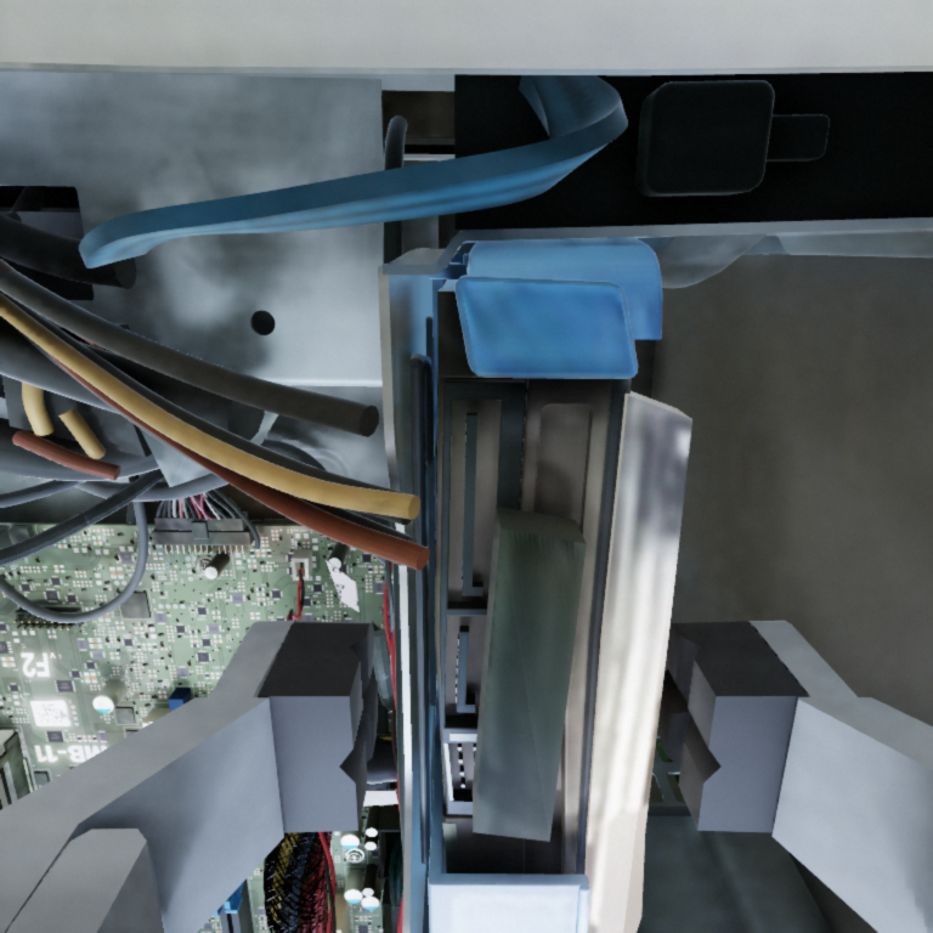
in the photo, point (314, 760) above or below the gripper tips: below
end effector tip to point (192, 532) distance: 15cm
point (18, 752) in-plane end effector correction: left: 17cm, then down: 12cm
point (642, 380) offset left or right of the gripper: right: 5cm
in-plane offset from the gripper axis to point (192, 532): left: 10cm, then down: 3cm
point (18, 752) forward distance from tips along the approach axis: 12cm
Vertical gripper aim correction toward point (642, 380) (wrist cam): up
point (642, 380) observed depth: 21cm
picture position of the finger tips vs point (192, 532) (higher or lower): lower
